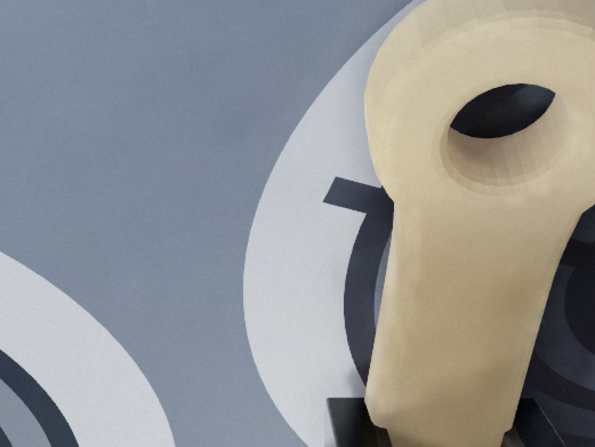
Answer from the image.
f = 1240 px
So how far away from us is the surface at (318, 39) in this picture? 13.4 centimeters
How far is the surface at (531, 246) from where the picture was taken? 13.6 centimeters
depth check: the surface at (335, 93) beyond the surface at (94, 436)? Return a boolean. False
